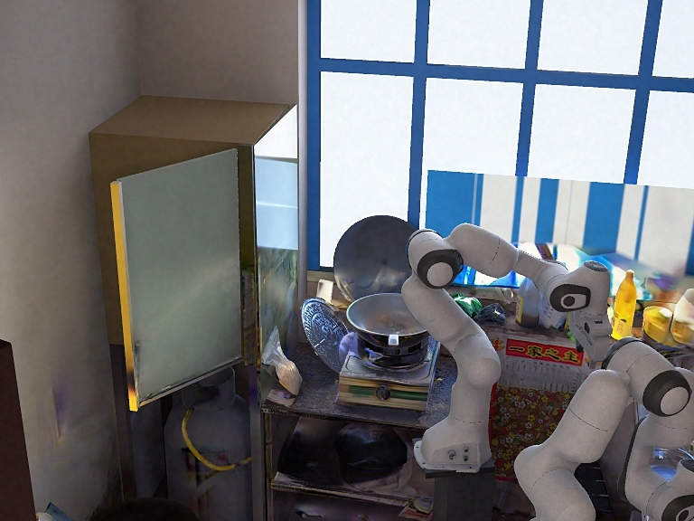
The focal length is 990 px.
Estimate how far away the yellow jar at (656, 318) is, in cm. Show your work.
True size ≈ 12.3 cm
Endpoints: (653, 342), (658, 306)
Size in the image = sqrt((658 - 653)^2 + (342 - 306)^2) = 36 px
Depth = focal length * true size / size in the image = 990 * 12.3 / 36 = 338.2 cm
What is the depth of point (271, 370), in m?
3.123
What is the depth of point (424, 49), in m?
3.187
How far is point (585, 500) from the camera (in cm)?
210.6
